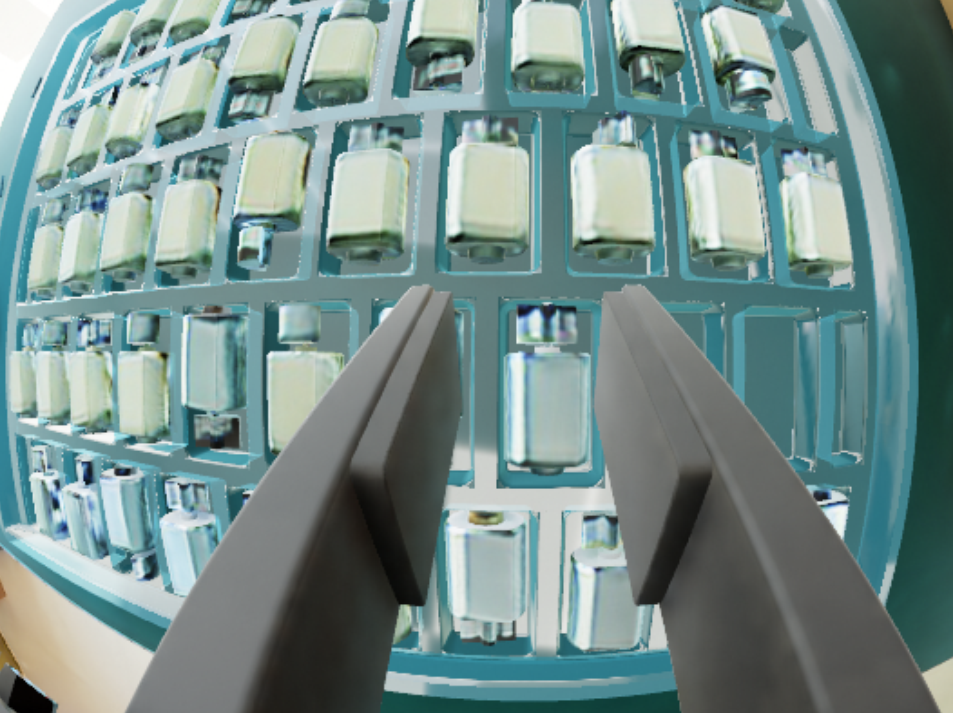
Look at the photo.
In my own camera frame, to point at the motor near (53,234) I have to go up.
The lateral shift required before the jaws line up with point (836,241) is 8.4 centimeters to the right.
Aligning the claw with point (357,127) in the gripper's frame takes 4.5 centimeters to the left and 4.0 centimeters up.
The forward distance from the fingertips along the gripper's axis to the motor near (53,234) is 4.4 centimeters.
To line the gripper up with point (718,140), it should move 5.2 centimeters to the right and 3.7 centimeters up.
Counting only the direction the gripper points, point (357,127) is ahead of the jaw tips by 5.4 centimeters.
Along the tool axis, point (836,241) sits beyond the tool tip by 3.4 centimeters.
